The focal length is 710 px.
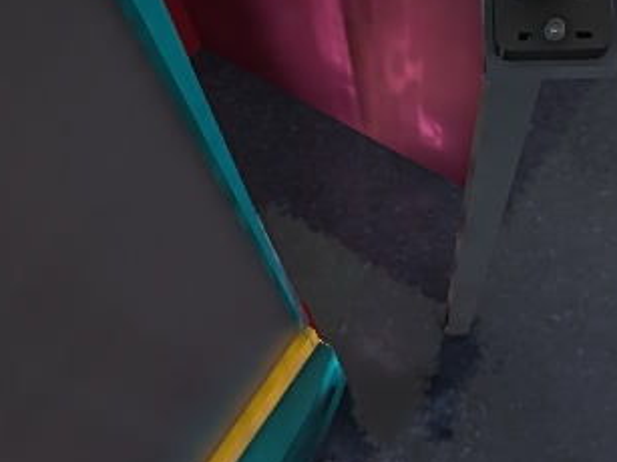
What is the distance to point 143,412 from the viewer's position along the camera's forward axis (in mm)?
711

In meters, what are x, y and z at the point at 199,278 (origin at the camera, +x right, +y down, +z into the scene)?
(-0.102, 0.046, 0.670)

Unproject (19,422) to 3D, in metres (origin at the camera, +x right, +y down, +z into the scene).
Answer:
(-0.217, 0.146, 0.533)

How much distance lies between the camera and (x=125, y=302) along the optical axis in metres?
0.578

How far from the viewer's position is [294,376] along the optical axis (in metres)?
1.069

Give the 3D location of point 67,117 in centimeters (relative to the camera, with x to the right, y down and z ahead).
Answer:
(-13.9, -6.4, 42.5)

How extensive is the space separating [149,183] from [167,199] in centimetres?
3.3

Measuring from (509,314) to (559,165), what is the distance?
33.6 centimetres

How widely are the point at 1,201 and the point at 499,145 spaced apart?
1.482ft

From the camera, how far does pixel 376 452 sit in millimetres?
1244

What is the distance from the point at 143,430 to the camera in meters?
0.733

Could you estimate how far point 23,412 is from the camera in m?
0.531

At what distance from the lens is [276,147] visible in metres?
1.532

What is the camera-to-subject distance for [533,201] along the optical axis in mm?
1401

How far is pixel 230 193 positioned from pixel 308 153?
35.89 inches

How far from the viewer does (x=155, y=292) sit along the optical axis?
2.008ft
